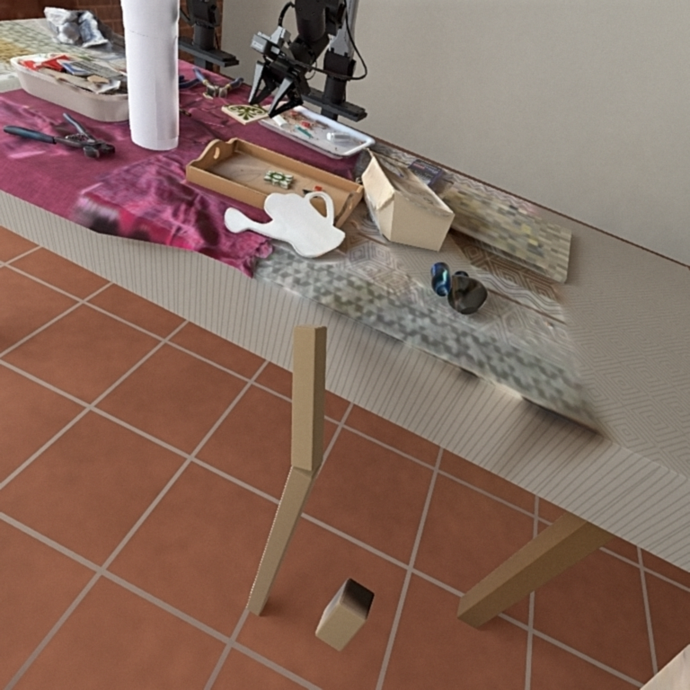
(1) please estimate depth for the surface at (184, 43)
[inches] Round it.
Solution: Roughly 56 inches from the viewpoint.
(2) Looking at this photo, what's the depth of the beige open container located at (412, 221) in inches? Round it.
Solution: Roughly 32 inches from the viewpoint.
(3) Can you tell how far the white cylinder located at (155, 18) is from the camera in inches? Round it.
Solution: The white cylinder located at (155, 18) sits about 29 inches away.
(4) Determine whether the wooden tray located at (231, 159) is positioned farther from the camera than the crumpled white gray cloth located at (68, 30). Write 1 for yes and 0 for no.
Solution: 0
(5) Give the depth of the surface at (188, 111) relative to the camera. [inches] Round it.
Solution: The depth is 41 inches.
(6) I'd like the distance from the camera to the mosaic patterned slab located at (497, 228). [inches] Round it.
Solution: Somewhere near 39 inches.
